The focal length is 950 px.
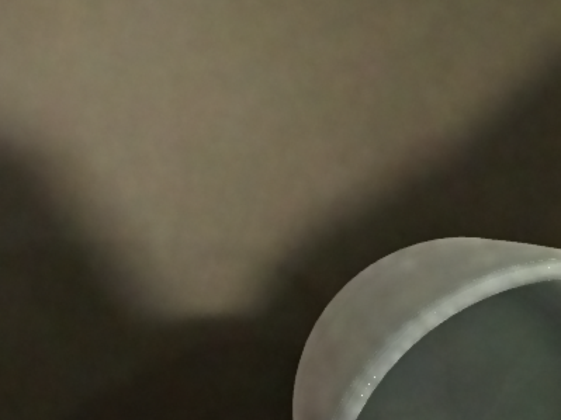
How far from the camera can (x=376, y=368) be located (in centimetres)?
15.9

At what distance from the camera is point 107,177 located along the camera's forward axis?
25.6cm

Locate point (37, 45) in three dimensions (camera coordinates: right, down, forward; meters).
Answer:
(-0.065, -0.044, 0.249)

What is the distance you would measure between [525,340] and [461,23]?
89 mm

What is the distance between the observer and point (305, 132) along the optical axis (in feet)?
0.855

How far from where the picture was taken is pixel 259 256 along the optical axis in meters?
0.264

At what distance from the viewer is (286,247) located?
0.868ft

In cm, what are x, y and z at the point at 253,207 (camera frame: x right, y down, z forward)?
(-0.7, -0.1, 26.2)

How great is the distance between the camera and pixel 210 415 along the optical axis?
0.269m

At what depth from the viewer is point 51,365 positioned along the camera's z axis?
0.860 feet

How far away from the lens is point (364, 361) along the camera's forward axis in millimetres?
165

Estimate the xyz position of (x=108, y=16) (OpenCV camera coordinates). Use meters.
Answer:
(-0.046, -0.052, 0.250)

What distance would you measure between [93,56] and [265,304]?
8.3cm

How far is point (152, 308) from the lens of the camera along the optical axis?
263mm
